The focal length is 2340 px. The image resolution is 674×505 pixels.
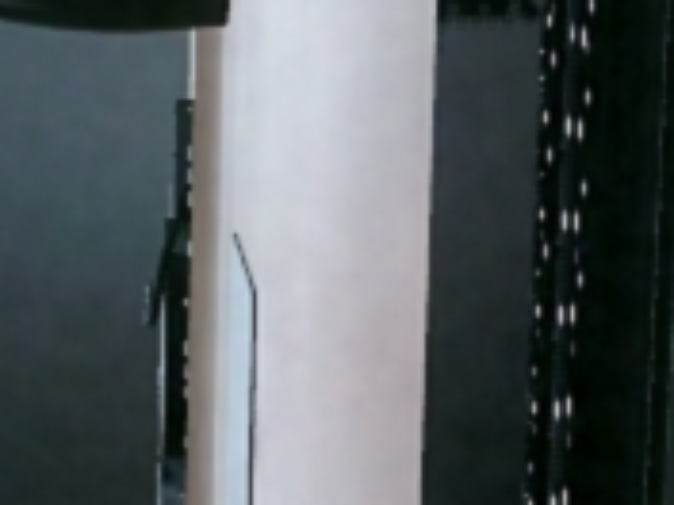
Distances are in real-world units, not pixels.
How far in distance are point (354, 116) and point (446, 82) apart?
247 mm

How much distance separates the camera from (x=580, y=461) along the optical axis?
0.619 feet

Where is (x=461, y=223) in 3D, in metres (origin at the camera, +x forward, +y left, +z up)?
(0.232, -0.012, 0.003)

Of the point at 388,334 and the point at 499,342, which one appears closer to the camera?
the point at 499,342

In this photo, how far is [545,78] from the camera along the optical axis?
188 mm

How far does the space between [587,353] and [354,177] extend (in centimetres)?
30.4

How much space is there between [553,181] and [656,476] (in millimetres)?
26

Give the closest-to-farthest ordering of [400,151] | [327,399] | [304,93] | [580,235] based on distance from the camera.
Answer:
[580,235]
[400,151]
[327,399]
[304,93]

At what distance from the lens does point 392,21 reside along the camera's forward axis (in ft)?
1.377

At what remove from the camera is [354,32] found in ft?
1.629

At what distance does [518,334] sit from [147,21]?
40.62 inches

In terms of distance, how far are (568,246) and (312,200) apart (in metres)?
0.425

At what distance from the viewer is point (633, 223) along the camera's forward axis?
18.7cm

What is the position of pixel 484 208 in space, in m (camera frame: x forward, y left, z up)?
(0.217, -0.014, 0.004)

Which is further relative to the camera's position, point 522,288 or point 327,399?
point 327,399

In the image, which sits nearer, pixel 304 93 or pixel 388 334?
pixel 388 334

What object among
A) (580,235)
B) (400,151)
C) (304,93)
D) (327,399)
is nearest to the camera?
(580,235)

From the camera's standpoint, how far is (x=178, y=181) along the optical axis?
1.482m

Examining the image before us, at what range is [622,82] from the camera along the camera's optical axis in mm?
185

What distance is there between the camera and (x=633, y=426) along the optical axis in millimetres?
189

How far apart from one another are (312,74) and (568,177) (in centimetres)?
43.5

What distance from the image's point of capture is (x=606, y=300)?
0.187 meters

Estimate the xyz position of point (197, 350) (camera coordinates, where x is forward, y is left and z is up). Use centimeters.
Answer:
(139.5, 8.3, -5.8)
